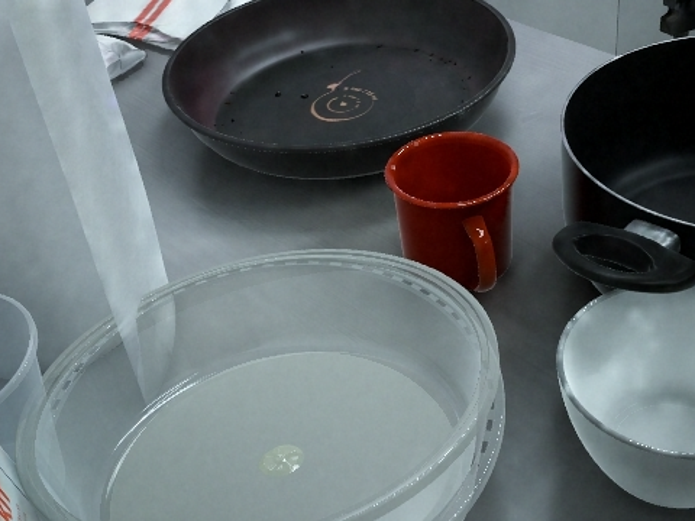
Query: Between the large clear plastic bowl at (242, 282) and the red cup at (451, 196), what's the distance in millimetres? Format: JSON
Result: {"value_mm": 182}
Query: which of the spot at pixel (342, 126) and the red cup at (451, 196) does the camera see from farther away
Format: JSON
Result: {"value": "spot at pixel (342, 126)"}
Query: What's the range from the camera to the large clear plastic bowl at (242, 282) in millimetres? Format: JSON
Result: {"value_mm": 648}
